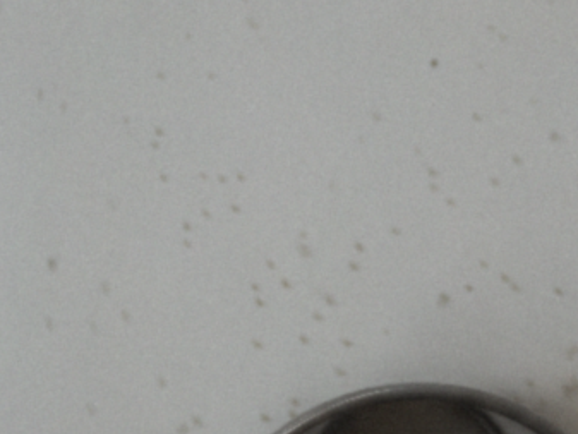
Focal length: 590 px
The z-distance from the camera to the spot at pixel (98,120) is 8 inches.
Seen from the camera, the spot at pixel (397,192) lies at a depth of 7 inches.
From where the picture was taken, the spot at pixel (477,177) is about 7 inches away.
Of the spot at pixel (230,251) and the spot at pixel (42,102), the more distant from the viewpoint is the spot at pixel (42,102).
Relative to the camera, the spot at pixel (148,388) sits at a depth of 7 inches.
